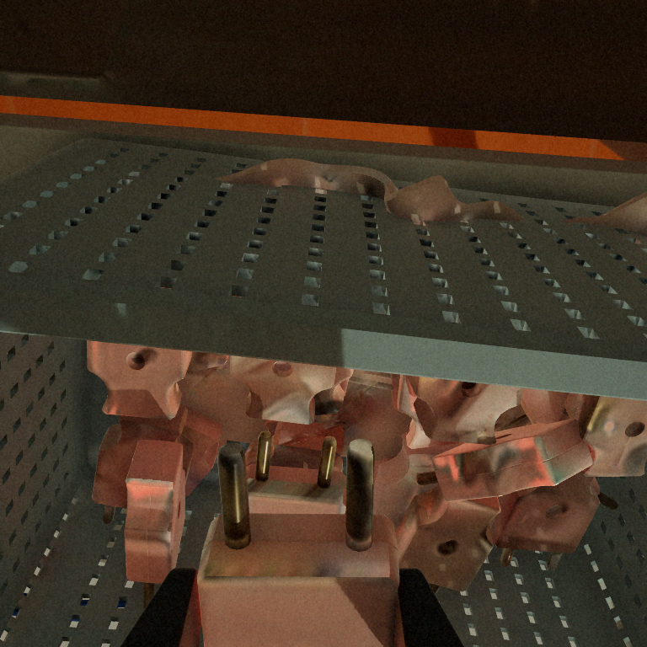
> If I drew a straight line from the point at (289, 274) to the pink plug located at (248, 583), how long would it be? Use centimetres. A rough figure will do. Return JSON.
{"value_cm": 7}
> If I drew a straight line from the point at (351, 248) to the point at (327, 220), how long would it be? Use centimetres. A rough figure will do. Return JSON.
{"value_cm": 2}
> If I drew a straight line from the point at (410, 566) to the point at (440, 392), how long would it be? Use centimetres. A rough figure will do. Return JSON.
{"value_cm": 8}
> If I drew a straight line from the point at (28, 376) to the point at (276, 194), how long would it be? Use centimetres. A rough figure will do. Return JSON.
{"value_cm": 11}
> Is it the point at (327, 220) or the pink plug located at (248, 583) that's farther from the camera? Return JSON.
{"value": "point at (327, 220)"}
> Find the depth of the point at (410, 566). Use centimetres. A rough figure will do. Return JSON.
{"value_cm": 25}
